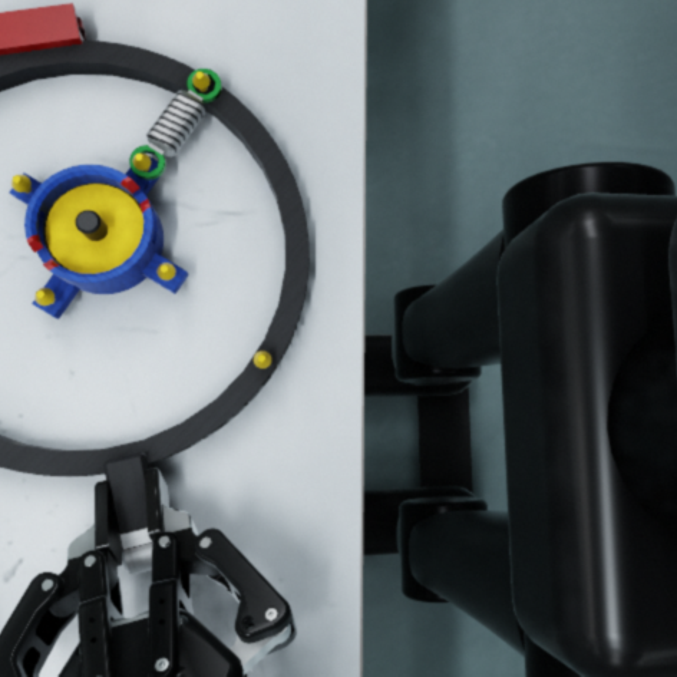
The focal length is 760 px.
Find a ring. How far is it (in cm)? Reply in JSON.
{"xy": [138, 458], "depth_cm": 37.7}
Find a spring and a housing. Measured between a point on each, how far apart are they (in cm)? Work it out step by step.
Spring: pixel (177, 111), depth ≈ 40.1 cm
Housing: pixel (33, 195), depth ≈ 37.5 cm
Difference in the image plane ≈ 7.9 cm
Depth difference = 40.1 − 37.5 = 2.6 cm
Distance = √(difference in the image plane² + depth difference²) = √(7.9² + 2.6²) = 8.3 cm
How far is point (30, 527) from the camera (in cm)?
38.5
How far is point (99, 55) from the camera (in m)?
0.41
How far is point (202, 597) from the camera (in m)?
0.39
